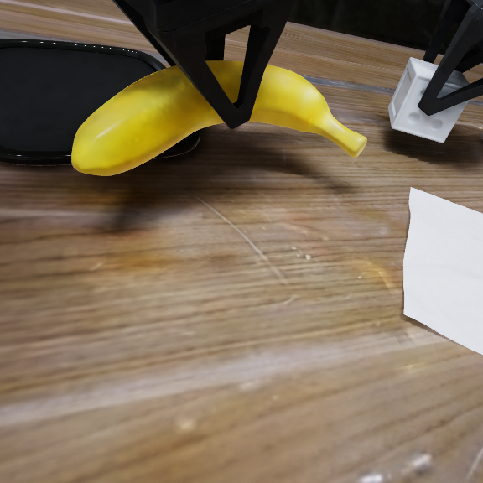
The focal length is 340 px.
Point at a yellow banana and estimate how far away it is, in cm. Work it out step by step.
Location: (158, 110)
Endpoints: (121, 90), (154, 156)
Size in the image = √((154 - 121)² + (156 - 90)²) = 74 px
True size ≈ 3.3 cm
Distance = focal length · true size / size in the image = 340 · 3.3 / 74 = 15.2 cm
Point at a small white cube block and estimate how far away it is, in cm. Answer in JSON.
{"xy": [431, 126], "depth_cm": 31.2}
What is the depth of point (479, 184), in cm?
34.0
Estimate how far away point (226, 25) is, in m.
0.15
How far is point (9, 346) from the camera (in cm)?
13.3
